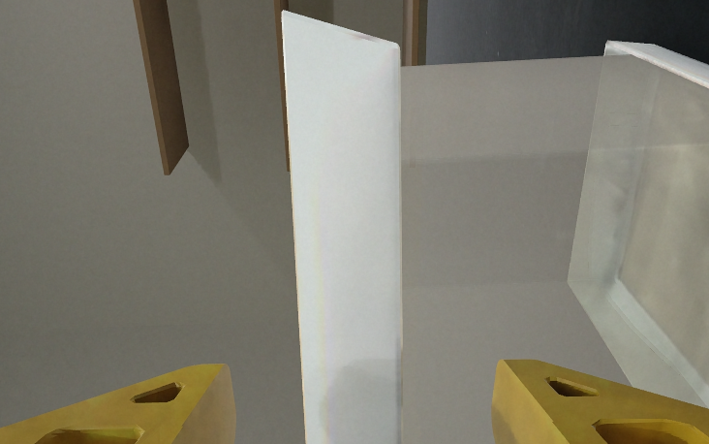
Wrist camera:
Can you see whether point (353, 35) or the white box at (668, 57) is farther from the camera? The white box at (668, 57).
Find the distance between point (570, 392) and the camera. 79 mm.
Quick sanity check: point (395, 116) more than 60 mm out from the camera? Yes.
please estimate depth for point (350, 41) 89 mm.
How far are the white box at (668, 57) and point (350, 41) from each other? 139 mm.
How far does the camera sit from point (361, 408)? 105 mm.
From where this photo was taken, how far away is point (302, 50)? 89 mm.
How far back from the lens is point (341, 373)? 103 mm.
